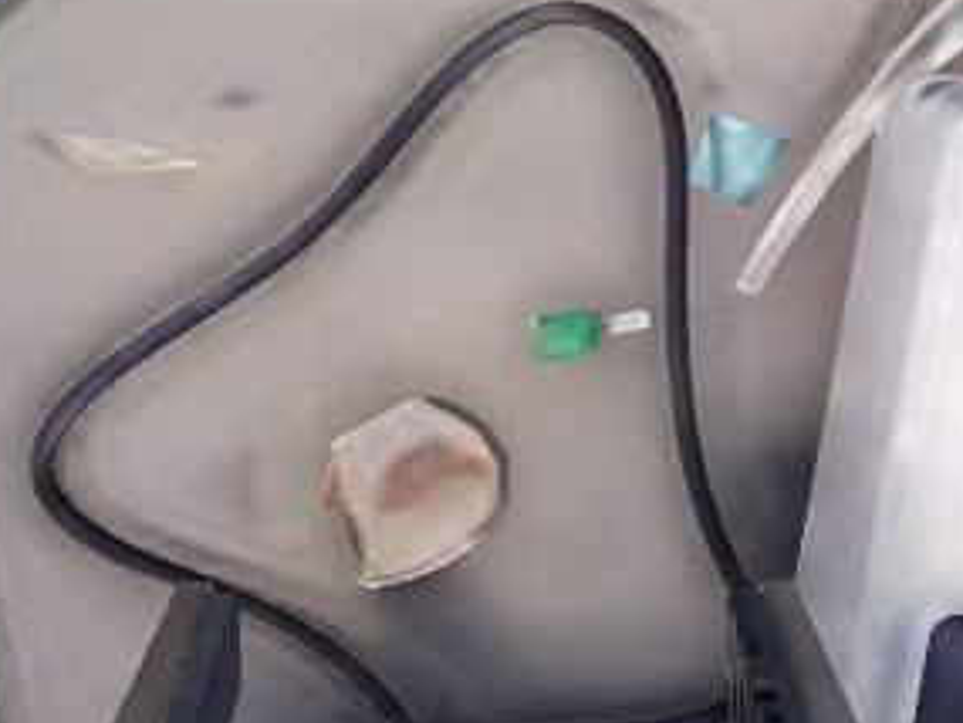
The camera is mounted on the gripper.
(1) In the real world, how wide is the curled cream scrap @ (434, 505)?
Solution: 0.023 m
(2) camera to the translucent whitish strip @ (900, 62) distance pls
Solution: 0.219 m
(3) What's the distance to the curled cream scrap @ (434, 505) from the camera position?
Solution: 0.219 m
